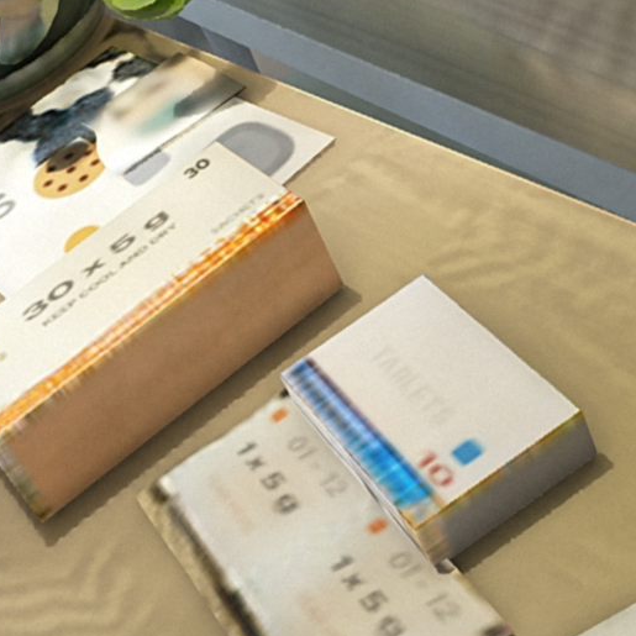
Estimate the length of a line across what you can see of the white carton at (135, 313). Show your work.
Actual span ~ 8.8 cm
Edge pixels: (82, 242), (200, 398)
Apparent span = sqrt((200 - 82)**2 + (398 - 242)**2) = 196 px
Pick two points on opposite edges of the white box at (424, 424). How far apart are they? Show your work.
Actual span ~ 7.3 cm
Edge pixels: (359, 480), (513, 350)
Apparent span = sqrt((513 - 359)**2 + (480 - 350)**2) = 202 px
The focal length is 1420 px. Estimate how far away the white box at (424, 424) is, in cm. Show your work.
Depth = focal length * actual span / apparent span = 1420 * 7.3 / 202 = 51.3 cm
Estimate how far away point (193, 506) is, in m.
0.552
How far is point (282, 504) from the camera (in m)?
0.534
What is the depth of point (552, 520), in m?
0.485
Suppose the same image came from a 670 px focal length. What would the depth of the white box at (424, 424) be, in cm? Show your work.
Depth = focal length * actual span / apparent span = 670 * 7.3 / 202 = 24.2 cm
